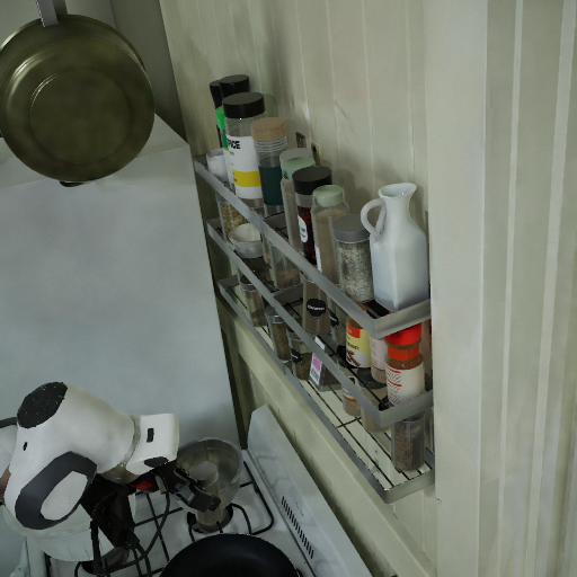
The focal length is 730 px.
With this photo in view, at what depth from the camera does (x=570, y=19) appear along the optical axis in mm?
576

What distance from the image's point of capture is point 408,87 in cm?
73.2

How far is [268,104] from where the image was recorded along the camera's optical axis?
110.2 centimetres

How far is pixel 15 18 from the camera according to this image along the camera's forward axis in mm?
1893

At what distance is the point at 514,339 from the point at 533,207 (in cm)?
13.9

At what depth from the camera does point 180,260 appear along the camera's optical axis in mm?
1505

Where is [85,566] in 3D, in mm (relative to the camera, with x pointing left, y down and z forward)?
(437, 597, 1577)

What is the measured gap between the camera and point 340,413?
4.088 ft

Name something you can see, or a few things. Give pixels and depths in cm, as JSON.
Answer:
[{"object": "hanging metal pan", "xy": [58, 130], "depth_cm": 108.7}, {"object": "seasoning jar", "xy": [355, 280], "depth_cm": 81.4}, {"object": "red lid jar", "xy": [409, 365], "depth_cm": 83.5}, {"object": "white ceramic cruet", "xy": [393, 277], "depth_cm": 77.6}, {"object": "spice jar", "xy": [401, 442], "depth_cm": 91.8}]

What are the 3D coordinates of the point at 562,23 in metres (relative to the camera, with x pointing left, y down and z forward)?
(-0.218, -0.211, 0.584)

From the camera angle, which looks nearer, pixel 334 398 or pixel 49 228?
pixel 334 398

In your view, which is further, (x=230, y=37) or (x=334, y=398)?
(x=334, y=398)

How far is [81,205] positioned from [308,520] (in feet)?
2.422

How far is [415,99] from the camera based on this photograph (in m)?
0.727

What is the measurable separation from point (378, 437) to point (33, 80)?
0.724 metres

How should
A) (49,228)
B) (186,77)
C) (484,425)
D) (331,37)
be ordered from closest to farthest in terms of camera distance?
(484,425)
(331,37)
(49,228)
(186,77)

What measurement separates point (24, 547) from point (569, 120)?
1.434 metres

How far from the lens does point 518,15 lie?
1.862 feet
